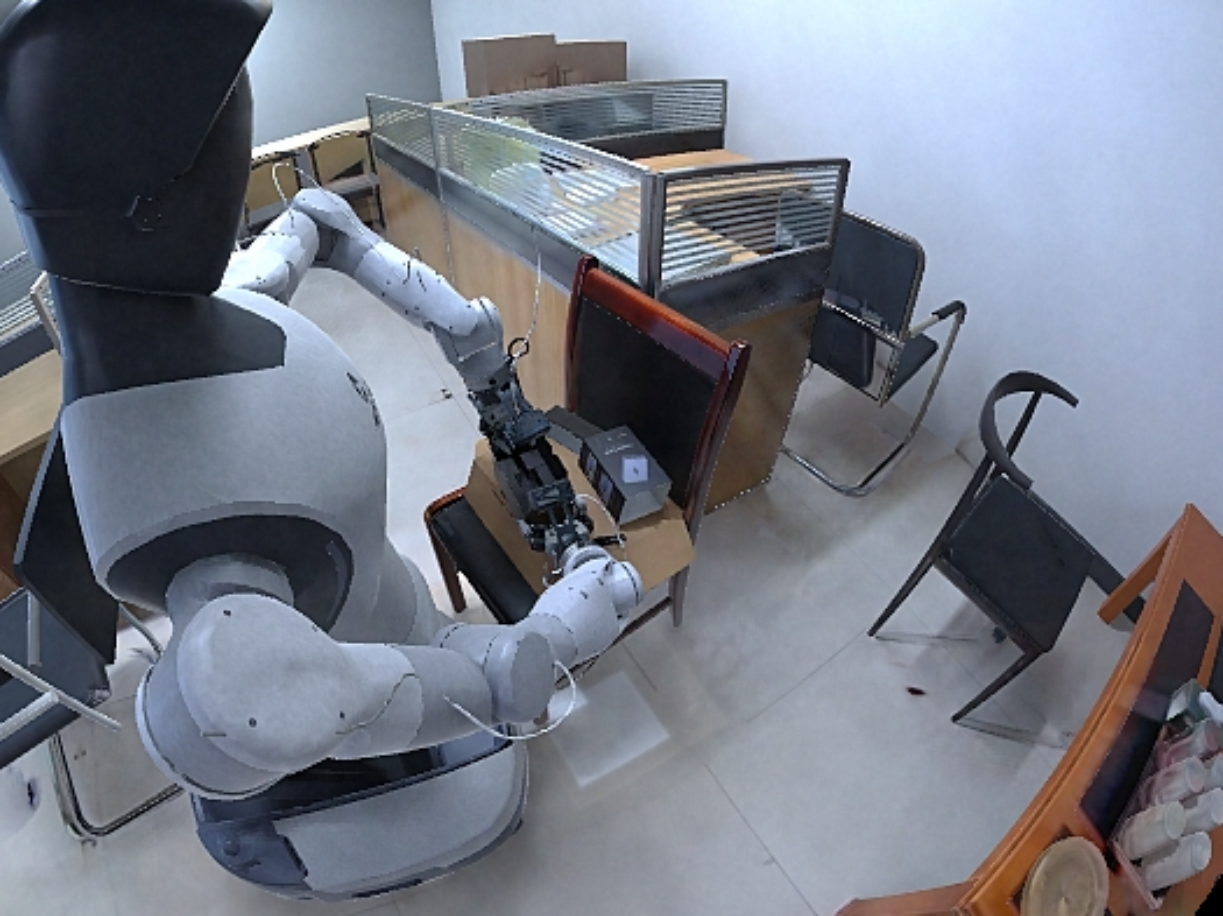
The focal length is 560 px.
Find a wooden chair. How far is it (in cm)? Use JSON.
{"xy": [646, 341], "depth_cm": 101.3}
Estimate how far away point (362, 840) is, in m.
0.761
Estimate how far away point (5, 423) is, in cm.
110.8
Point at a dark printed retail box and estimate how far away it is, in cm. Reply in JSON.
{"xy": [620, 492], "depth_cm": 100.7}
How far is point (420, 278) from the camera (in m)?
0.784
